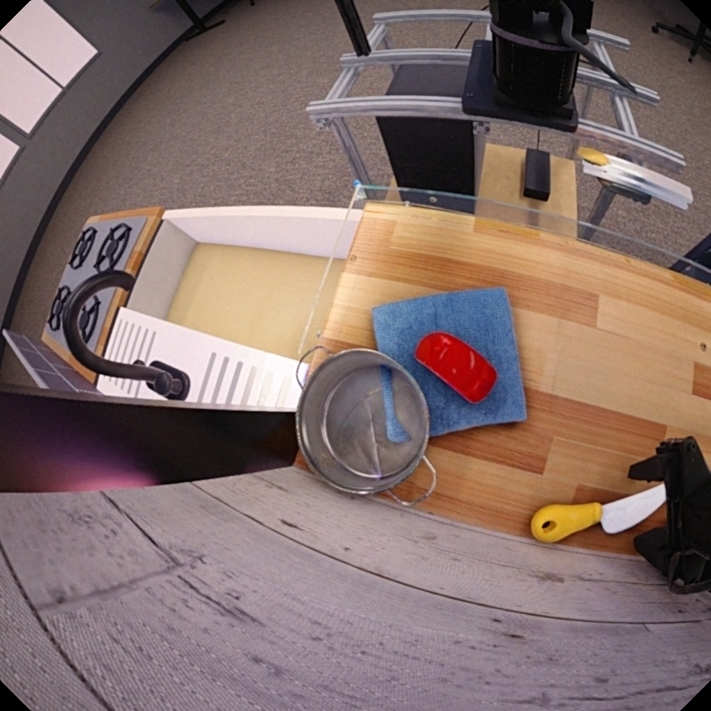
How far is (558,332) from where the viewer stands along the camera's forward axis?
0.722 feet

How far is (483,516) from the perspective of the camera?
0.209 metres

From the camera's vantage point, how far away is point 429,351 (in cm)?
21.7

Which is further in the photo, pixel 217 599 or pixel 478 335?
pixel 478 335

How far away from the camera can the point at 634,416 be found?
7.38 inches

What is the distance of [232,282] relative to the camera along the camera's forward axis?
1.461 feet

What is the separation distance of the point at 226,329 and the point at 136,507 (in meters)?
0.356

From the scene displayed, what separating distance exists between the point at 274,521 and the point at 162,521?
0.181ft

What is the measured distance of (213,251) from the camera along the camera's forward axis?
469 mm

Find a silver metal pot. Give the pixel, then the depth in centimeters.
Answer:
(341, 383), 25.8 centimeters

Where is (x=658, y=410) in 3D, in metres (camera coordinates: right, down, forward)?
(0.238, 0.043, 0.181)

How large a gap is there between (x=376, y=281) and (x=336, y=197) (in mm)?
819

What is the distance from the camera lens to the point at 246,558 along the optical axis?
0.323ft

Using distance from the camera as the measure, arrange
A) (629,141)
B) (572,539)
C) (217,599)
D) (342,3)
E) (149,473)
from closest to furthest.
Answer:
(217,599) < (149,473) < (572,539) < (629,141) < (342,3)

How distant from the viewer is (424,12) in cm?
36.9

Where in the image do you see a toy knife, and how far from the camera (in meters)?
[623, 512], 0.169 meters

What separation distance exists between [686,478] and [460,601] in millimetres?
148

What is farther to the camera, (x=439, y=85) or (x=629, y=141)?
(x=439, y=85)

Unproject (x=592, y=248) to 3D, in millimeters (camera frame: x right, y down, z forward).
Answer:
(202, -92, 222)
